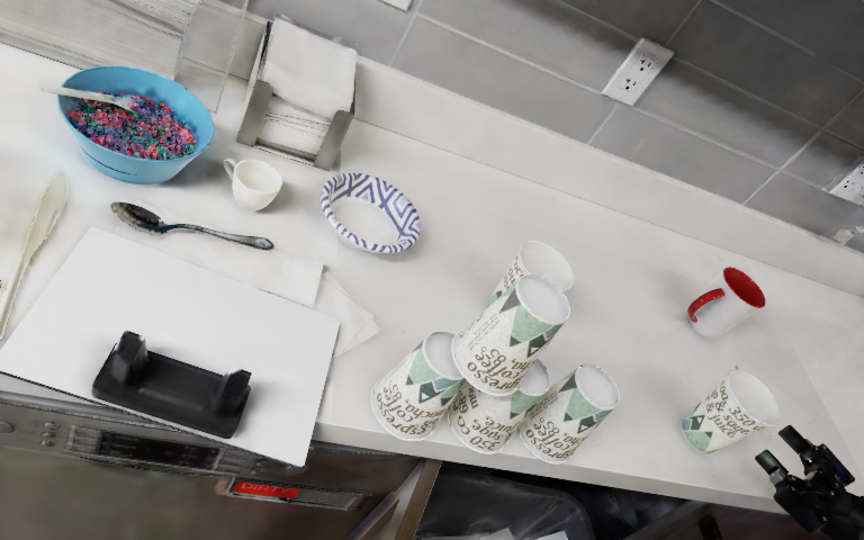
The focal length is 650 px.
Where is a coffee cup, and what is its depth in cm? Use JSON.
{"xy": [397, 403], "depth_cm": 71.8}
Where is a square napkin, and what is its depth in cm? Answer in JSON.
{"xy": [320, 73], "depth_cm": 92.1}
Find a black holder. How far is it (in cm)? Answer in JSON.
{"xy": [119, 380], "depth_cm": 61.4}
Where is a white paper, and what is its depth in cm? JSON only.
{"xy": [299, 285], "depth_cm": 81.0}
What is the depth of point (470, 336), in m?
0.680
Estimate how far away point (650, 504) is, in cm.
162.6
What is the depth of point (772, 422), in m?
0.903
